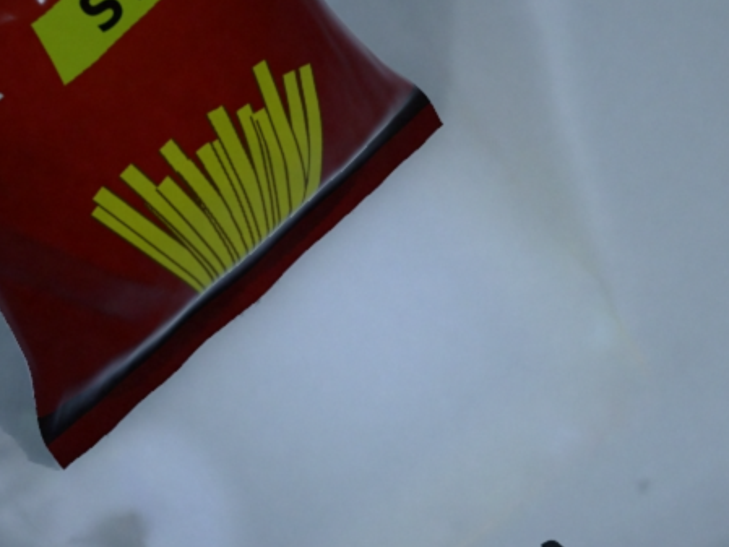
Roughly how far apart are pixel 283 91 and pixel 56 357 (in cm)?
9.1

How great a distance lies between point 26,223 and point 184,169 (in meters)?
0.04

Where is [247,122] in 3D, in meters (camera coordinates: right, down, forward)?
(-0.030, -0.039, 1.062)

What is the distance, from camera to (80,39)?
103.8cm

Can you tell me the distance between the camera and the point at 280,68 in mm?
1066

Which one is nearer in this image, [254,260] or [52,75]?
[52,75]

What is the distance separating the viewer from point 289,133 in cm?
107.3

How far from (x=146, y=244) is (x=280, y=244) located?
2.58 inches

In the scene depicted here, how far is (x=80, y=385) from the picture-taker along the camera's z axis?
3.556ft

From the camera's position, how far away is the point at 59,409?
3.572ft

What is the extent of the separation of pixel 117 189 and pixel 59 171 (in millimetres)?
17

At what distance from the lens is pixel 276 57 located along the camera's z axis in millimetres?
1065

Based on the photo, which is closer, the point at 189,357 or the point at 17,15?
the point at 17,15

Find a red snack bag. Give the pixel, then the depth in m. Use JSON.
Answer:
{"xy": [51, 57], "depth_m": 1.035}

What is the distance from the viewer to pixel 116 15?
3.414 feet

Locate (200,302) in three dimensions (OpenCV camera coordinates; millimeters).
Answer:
(-44, 8, 1107)

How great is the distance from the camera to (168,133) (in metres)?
1.05

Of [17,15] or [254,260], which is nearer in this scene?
[17,15]
